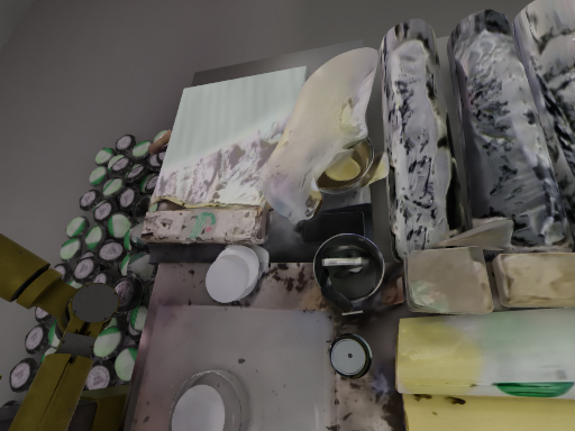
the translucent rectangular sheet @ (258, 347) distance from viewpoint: 29.0 in.
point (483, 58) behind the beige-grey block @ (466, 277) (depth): 12.1 in.
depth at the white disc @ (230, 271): 32.6 in.
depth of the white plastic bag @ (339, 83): 36.5 in.
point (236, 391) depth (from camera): 26.9 in.
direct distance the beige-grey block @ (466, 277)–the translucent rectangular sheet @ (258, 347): 20.0 in.
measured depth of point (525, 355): 23.0 in.
